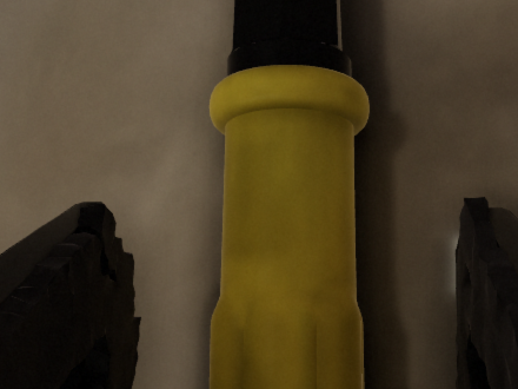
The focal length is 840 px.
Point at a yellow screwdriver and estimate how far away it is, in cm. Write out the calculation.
Location: (297, 55)
Endpoints: (223, 180), (354, 180)
Size in pixels = 354 - 223 = 131 px
Actual size ~ 1.4 cm
Distance from the camera = focal length * actual size / size in pixels = 840 * 1.4 / 131 = 9.0 cm
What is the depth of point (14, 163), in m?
0.124
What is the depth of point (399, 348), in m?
0.097
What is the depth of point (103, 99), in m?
0.121
